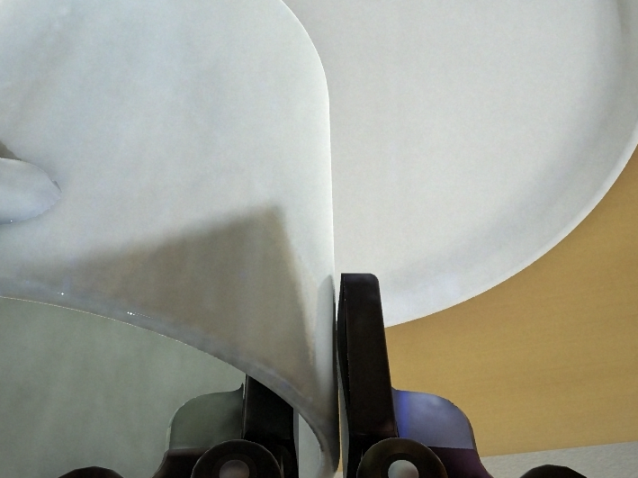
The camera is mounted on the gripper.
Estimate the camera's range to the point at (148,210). 9.8 centimeters
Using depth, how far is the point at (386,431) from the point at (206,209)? 4.1 centimeters
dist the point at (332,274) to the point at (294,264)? 2.1 centimeters
